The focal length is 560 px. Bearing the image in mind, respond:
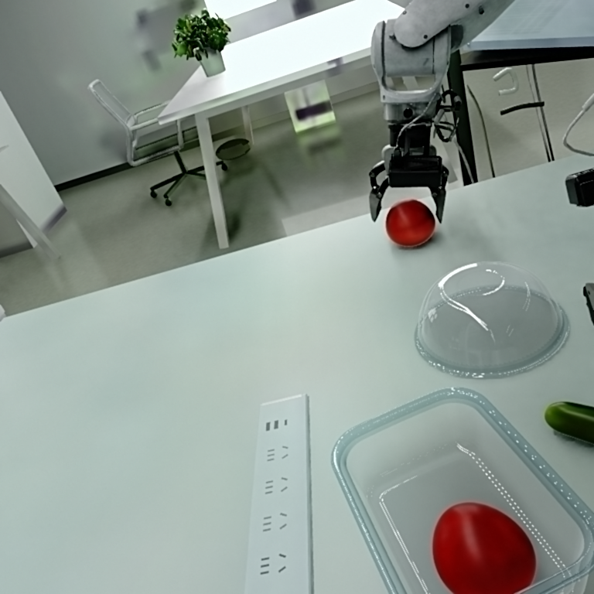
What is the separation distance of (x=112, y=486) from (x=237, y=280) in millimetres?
423

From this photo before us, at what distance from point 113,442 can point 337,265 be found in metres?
0.421

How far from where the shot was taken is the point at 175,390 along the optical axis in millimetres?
747

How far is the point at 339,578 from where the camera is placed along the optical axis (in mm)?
456

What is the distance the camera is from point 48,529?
604 millimetres

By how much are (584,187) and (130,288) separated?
2.632 feet

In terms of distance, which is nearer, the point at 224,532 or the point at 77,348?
the point at 224,532

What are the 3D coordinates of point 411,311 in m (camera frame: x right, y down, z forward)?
(0.149, 0.019, 0.733)

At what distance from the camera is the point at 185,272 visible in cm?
105.4

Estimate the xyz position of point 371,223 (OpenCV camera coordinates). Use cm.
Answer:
(13.0, -12.8, 98.5)

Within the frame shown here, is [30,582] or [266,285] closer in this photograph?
[30,582]

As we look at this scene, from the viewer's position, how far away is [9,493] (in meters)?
0.673

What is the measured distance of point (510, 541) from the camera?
0.378 metres

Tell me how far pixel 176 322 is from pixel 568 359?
22.44 inches

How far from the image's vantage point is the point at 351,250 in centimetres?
92.4

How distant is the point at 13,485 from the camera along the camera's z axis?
684 millimetres

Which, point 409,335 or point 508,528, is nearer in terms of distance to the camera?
point 508,528
